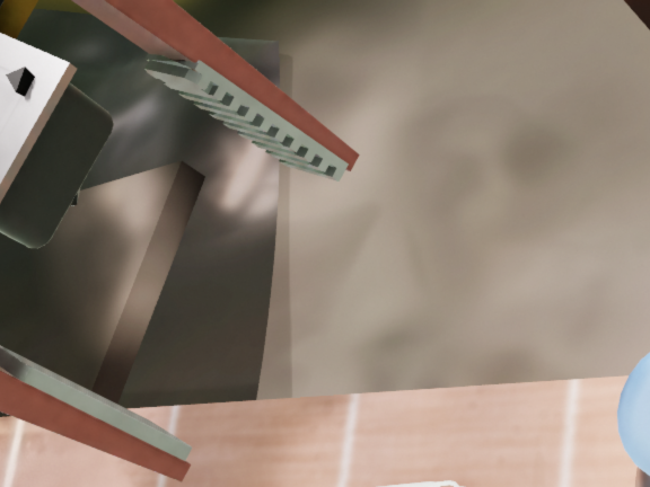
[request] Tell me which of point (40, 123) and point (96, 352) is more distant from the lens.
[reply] Point (96, 352).
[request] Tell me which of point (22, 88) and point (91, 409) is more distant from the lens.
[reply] Point (91, 409).
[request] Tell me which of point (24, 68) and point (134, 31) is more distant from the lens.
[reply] Point (134, 31).
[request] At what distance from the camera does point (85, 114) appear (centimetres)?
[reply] 22.9 centimetres.
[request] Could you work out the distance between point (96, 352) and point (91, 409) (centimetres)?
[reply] 93.7 centimetres.
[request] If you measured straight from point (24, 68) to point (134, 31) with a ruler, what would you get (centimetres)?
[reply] 6.5 centimetres.
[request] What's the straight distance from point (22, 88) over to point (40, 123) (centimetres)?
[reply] 0.6 centimetres.
